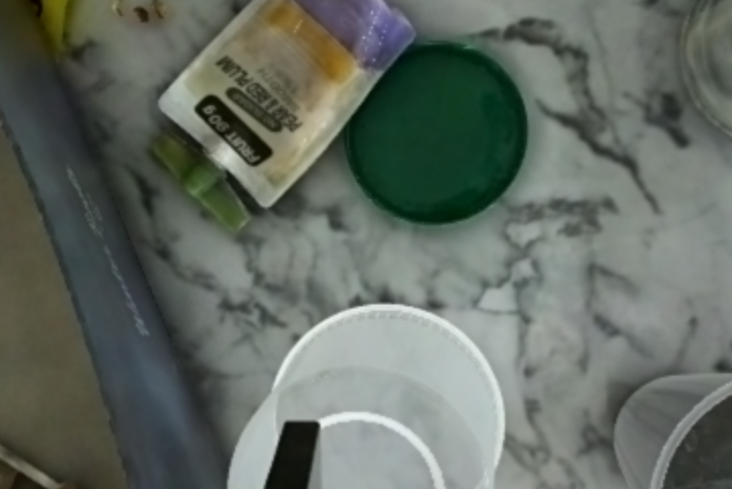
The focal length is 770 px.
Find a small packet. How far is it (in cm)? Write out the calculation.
Pixel: (254, 92)
Opposite edges: (233, 18), (344, 123)
Apparent span = sqrt((344 - 233)^2 + (123 - 18)^2) = 153 px
Real span ≈ 7.5 cm
Depth = focal length * real span / apparent span = 770 * 7.5 / 153 = 37.7 cm
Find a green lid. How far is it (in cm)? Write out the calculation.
Pixel: (434, 126)
Opposite edges: (385, 211), (496, 62)
Apparent span = sqrt((496 - 385)^2 + (211 - 62)^2) = 186 px
Real span ≈ 8.8 cm
Depth = focal length * real span / apparent span = 770 * 8.8 / 186 = 36.4 cm
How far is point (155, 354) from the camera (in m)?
0.357
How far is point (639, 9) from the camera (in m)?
0.363
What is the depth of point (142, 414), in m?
0.308
